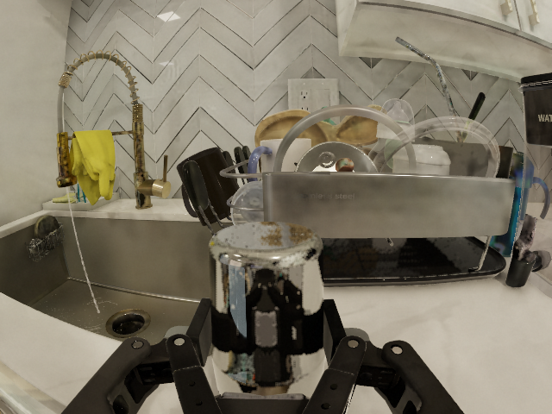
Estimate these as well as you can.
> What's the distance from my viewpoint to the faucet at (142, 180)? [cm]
64.1 centimetres
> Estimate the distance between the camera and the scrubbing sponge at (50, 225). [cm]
61.7 centimetres
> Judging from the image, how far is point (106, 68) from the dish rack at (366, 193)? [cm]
87.1 centimetres
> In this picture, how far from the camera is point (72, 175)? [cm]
48.5 centimetres
